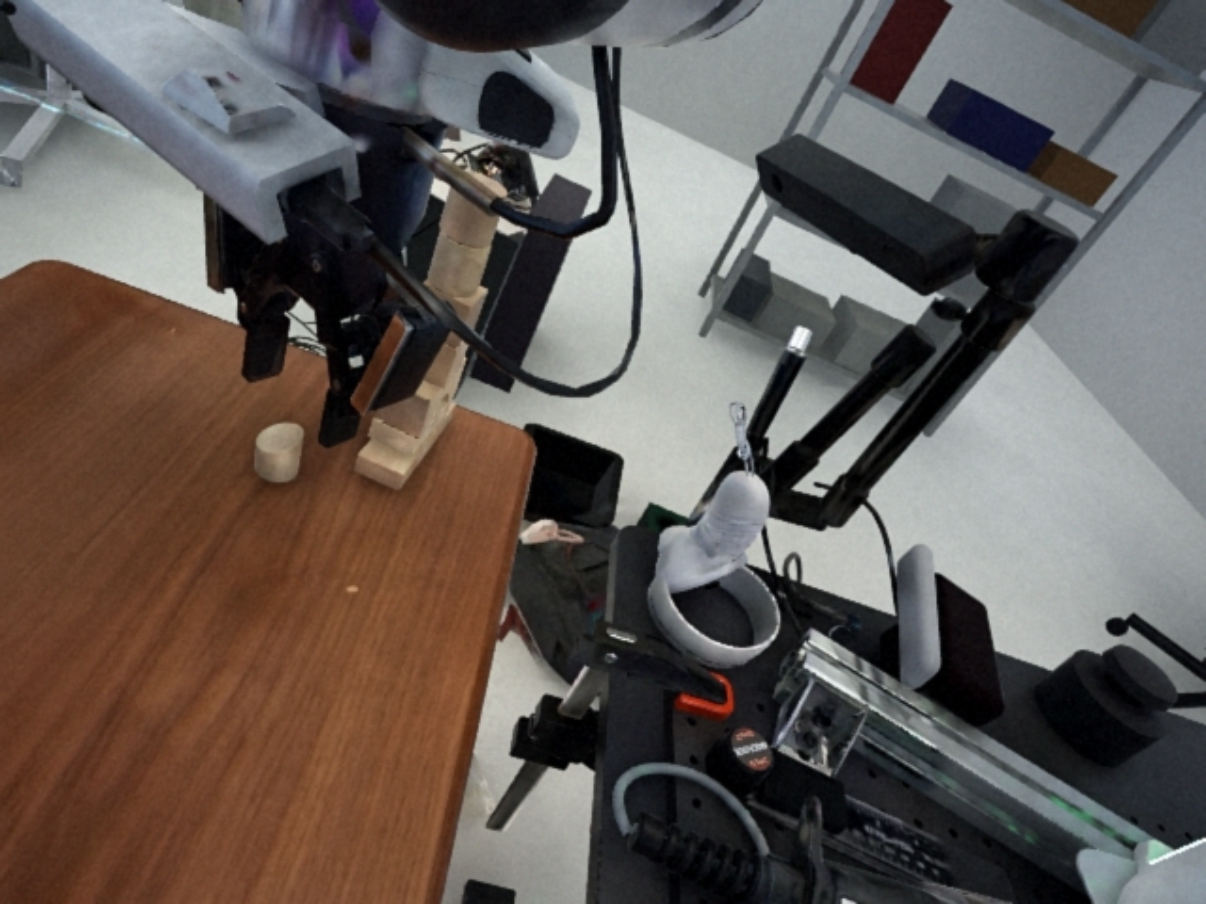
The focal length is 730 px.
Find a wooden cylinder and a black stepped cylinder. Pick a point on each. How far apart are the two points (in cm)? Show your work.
Wooden cylinder: at (274, 439), depth ≈ 40.0 cm
Black stepped cylinder: at (1099, 712), depth ≈ 56.3 cm
Offset in the image plane ≈ 60.1 cm
Depth offset = 56.3 - 40.0 = 16.3 cm
Distance = √(offset in the image plane² + depth offset²) = √(60.1² + 16.3²) = 62.3 cm
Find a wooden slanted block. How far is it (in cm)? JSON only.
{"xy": [385, 462], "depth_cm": 43.4}
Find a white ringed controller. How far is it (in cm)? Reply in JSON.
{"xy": [743, 507], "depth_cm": 47.3}
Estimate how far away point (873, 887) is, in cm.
35.4
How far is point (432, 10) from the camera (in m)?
0.161
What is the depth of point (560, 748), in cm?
47.7
